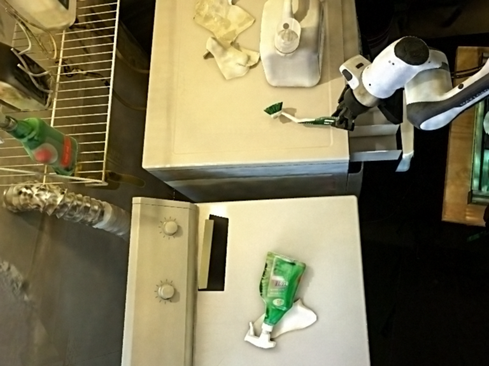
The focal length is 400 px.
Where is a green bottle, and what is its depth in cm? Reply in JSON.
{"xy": [273, 285], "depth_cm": 114.7}
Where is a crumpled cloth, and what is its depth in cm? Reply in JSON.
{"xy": [213, 14], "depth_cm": 133.3}
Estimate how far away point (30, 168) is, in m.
1.216
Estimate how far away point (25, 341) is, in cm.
117.2
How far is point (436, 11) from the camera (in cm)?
230.0
